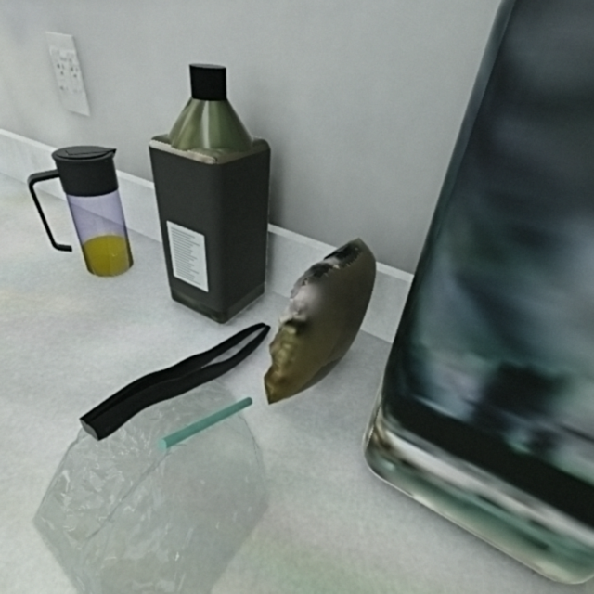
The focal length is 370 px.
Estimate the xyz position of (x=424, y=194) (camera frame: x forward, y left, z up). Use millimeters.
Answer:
(416, -142, 114)

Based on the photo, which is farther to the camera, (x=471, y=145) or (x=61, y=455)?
(x=61, y=455)

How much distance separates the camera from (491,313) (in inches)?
8.19

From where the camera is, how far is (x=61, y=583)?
27.2cm

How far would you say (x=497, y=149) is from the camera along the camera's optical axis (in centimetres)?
17.2

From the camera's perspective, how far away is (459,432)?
260mm

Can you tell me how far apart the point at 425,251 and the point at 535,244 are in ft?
0.194

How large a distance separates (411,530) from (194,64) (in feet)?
1.611

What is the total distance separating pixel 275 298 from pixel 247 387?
0.178m

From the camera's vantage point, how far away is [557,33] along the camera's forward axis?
0.469ft

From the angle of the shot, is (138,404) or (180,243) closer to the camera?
(138,404)

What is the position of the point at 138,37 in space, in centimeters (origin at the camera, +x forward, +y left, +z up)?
(52.3, 22.1, 36.3)

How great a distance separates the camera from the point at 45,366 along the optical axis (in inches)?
17.01

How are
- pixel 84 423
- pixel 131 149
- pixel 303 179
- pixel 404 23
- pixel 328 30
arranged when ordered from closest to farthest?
pixel 84 423 → pixel 404 23 → pixel 328 30 → pixel 303 179 → pixel 131 149

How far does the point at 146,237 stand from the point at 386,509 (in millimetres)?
595

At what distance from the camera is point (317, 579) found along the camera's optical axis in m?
0.286

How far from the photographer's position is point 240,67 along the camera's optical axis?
1.515 feet
